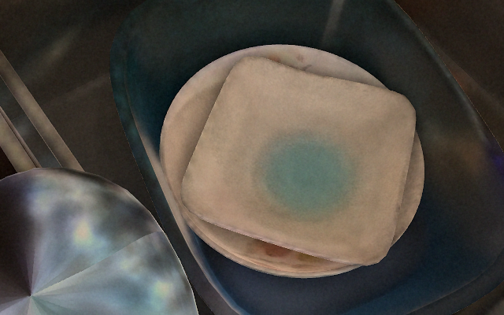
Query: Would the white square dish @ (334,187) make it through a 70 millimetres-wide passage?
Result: no
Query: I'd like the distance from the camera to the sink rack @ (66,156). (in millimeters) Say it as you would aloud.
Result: three hundred twenty-one millimetres
